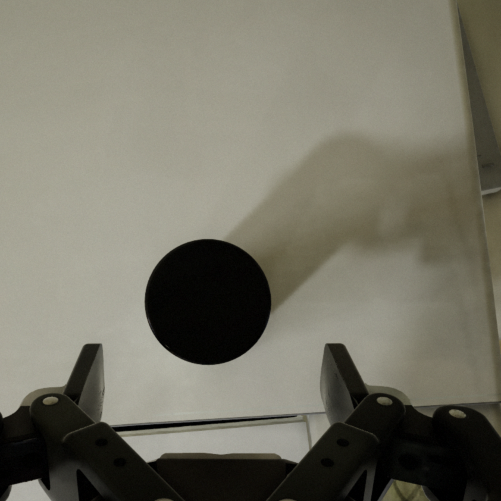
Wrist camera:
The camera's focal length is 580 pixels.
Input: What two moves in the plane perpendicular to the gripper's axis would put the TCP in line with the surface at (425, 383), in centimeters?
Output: To center the surface at (425, 383) on the tool axis, the gripper moves 10.7cm to the right and 4.5cm down.
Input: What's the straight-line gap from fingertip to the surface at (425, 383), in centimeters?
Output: Estimated at 12.9cm.
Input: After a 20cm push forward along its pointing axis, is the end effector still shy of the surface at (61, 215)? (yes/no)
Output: No.
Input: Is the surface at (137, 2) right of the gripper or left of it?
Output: Left, as far as I can tell.
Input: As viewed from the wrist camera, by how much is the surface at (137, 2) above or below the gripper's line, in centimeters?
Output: It's 13.1cm up.
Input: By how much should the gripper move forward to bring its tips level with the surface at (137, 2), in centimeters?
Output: The surface at (137, 2) is 15.1cm ahead.
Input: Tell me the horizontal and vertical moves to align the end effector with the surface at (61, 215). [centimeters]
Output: The move is 7.5cm to the left and 2.9cm up.
